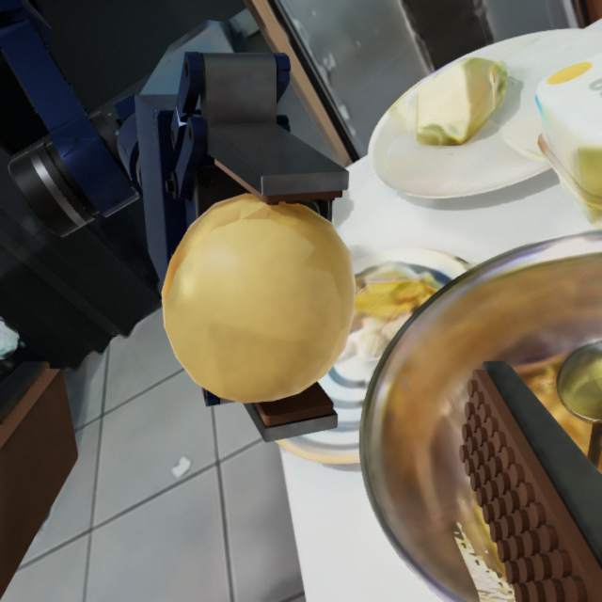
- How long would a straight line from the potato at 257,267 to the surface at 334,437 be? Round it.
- Around 0.31m
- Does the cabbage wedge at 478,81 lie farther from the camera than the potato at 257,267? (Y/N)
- Y
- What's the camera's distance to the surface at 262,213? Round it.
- Around 0.14m
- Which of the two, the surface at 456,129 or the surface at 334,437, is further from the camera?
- The surface at 456,129
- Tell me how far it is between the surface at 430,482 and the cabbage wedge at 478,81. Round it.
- Around 0.38m
